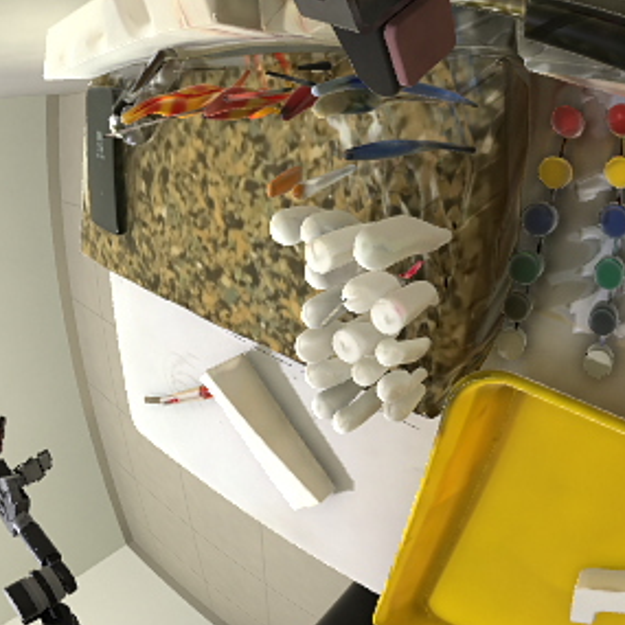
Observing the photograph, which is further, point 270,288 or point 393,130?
point 270,288

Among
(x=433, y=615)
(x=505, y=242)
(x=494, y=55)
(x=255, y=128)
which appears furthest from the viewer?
(x=433, y=615)

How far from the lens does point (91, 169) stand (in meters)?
0.463

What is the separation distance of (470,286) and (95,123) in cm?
41.0

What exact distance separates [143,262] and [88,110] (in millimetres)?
183

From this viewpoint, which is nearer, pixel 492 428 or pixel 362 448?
pixel 492 428

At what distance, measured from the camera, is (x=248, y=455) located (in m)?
0.533

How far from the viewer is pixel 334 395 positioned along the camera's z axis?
26.9 cm

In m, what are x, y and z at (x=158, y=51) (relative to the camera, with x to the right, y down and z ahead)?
(-0.138, -0.224, 0.344)

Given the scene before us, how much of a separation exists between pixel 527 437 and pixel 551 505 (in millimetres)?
65

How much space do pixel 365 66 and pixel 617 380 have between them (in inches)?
10.14

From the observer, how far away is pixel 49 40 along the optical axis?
1.284 feet

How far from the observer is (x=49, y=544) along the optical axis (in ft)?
2.334

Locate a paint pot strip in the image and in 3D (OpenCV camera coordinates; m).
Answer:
(558,176), at (0.136, -0.078, 0.227)

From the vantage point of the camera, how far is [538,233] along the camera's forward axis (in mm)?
245

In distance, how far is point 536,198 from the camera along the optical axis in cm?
25.6

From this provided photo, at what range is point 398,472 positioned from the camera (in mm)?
394

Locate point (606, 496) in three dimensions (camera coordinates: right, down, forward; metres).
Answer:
(0.212, 0.136, 0.272)
